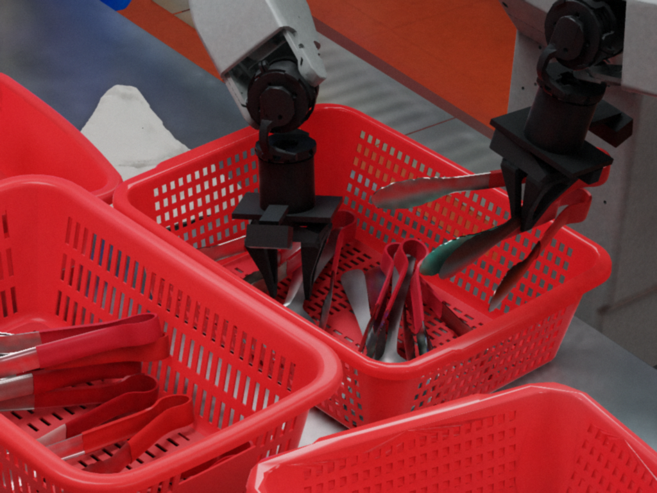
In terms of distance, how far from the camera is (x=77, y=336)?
2.536 m

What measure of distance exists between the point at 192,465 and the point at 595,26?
0.536 m

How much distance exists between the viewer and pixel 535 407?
2.303 m

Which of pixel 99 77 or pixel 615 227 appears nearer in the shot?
pixel 615 227

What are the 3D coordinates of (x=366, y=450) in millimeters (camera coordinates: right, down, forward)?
(32, 171, 2223)

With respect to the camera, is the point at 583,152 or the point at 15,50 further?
the point at 15,50

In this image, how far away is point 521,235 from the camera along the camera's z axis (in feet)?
8.949

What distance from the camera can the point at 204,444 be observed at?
229.0 cm

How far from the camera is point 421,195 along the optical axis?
8.373ft

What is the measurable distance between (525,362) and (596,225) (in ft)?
0.825

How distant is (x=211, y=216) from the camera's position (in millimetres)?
2794

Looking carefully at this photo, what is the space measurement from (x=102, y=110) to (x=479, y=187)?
65.5 cm

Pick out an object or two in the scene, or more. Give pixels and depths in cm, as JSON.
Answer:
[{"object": "nested red basket", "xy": [544, 445], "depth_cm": 231.7}]

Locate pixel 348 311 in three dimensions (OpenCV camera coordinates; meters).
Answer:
(0.020, 0.067, 2.758)

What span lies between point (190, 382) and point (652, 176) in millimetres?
581

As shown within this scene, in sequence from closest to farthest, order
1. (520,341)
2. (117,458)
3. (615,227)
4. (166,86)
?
(117,458) < (520,341) < (615,227) < (166,86)

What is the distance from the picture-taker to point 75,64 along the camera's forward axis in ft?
10.442

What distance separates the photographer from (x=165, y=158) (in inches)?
117.28
